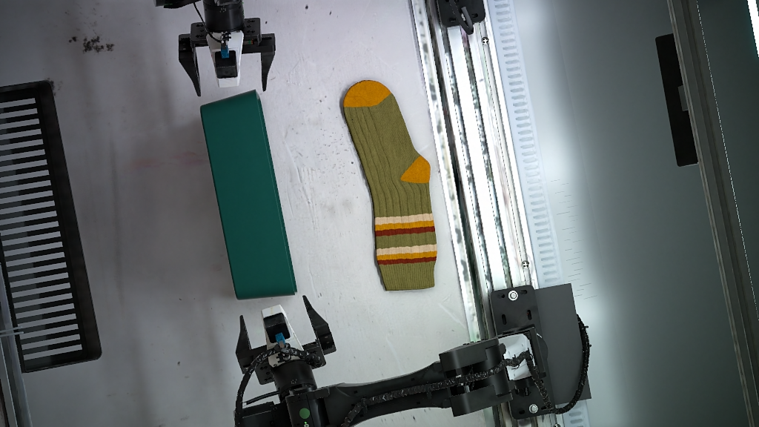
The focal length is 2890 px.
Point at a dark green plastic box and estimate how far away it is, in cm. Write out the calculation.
Position in the image: (250, 186)
Opposite edges: (228, 97), (267, 297)
Apparent size = sqrt((267 - 228)^2 + (297 - 97)^2) = 204 px
Real size: about 29.7 cm
Depth = focal length * real size / apparent size = 2890 * 29.7 / 204 = 420.8 cm
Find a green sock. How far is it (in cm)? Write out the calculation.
Position in the image: (408, 199)
Opposite edges: (373, 80), (420, 289)
Apparent size = sqrt((420 - 373)^2 + (289 - 80)^2) = 214 px
Real size: about 32.7 cm
Depth = focal length * real size / apparent size = 2890 * 32.7 / 214 = 441.6 cm
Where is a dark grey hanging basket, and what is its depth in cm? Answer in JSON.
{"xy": [71, 255], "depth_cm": 406.2}
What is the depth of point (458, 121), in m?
4.46
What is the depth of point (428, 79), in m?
4.47
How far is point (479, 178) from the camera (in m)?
4.45
